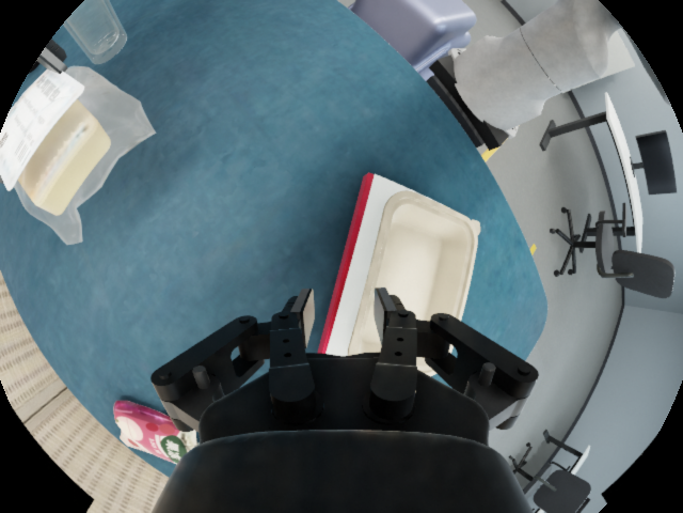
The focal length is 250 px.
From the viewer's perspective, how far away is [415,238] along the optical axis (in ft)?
0.919

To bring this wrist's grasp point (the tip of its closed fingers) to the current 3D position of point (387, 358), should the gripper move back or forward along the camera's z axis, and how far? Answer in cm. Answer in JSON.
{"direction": "back", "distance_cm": 8.1}

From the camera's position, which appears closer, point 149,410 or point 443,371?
point 443,371

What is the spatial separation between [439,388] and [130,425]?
1.106 ft

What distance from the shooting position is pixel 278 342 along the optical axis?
0.083 m

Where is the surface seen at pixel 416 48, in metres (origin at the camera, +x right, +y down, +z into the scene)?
(0.154, -0.424, 0.371)

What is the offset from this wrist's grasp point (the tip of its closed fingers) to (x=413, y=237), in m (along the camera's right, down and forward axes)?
(0.081, -0.052, 0.125)

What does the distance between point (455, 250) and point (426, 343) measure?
0.652 feet

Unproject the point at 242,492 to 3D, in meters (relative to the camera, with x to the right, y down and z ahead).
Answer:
(-0.011, 0.026, 0.017)

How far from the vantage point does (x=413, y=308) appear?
28.3 cm

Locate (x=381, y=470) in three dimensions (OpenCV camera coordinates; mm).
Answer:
(4, 24, 20)

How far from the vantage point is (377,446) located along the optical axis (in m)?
0.024

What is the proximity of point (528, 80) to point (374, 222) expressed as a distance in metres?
0.294

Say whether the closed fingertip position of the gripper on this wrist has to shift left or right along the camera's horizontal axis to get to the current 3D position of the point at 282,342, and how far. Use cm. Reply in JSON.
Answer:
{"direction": "left", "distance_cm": 2.3}

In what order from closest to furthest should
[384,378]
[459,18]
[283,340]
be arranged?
[384,378]
[283,340]
[459,18]

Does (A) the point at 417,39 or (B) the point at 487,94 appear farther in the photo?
(A) the point at 417,39

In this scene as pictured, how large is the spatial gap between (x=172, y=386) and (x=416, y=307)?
0.266 metres

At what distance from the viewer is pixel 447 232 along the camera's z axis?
275 mm

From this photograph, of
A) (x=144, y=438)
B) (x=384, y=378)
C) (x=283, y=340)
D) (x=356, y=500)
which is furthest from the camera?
(x=144, y=438)

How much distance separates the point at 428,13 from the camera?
284mm

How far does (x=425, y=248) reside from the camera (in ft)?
0.933

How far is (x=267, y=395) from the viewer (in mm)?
64

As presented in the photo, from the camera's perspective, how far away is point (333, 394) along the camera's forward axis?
0.065 m

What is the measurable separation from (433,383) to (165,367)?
92 millimetres

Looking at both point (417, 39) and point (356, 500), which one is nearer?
point (356, 500)

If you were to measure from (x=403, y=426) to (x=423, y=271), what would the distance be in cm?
24.8

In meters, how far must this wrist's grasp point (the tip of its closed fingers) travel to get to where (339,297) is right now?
0.105
